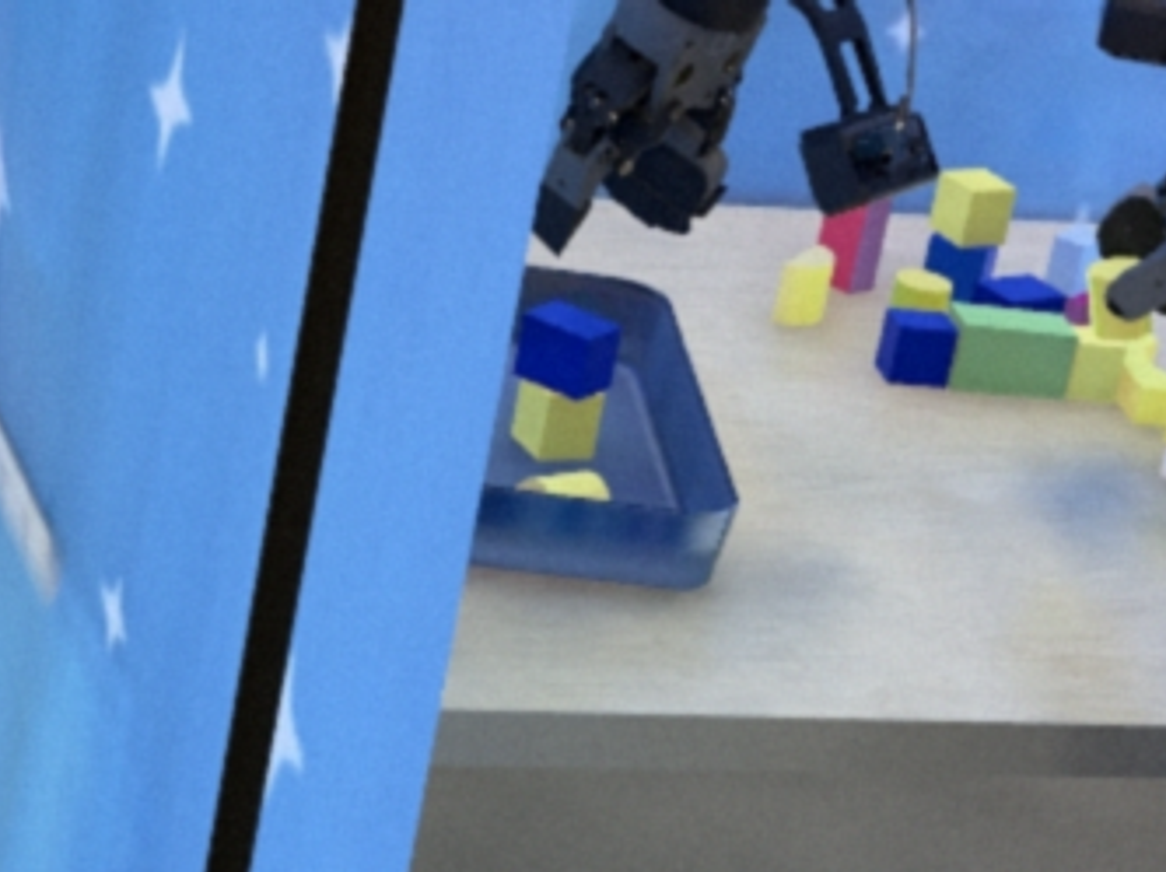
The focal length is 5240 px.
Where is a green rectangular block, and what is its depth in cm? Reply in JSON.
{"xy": [992, 341], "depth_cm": 251.8}
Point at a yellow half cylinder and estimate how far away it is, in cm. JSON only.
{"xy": [807, 281], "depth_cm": 255.4}
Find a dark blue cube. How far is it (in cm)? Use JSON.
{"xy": [554, 358], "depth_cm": 232.4}
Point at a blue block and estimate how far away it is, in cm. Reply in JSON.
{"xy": [905, 334], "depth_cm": 250.7}
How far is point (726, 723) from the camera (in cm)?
214.3
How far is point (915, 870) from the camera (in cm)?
373.8
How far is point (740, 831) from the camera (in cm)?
373.7
